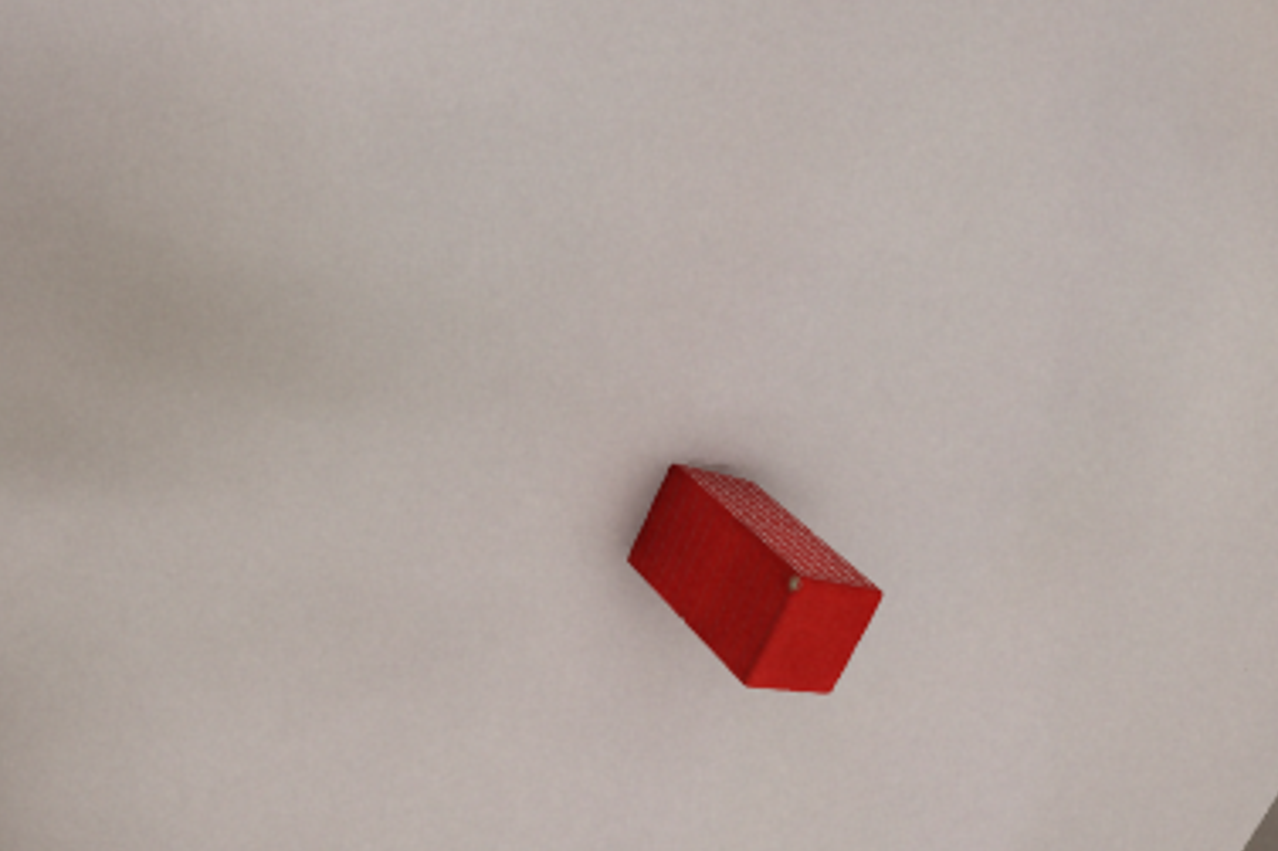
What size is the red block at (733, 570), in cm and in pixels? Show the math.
Real span ≈ 4.4 cm
Endpoints: (653, 502), (846, 665)
Span in the image = √((846 − 653)² + (665 − 502)²) = 253 px
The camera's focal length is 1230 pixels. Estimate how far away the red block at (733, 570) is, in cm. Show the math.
Depth = focal length × real span ÷ span in the image = 1230 × 4.4 ÷ 253 = 21.4 cm
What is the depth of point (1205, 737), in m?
0.402
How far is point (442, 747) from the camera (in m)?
0.219
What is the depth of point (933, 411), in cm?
24.2
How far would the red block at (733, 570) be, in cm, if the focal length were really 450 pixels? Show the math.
Depth = focal length × real span ÷ span in the image = 450 × 4.4 ÷ 253 = 7.8 cm
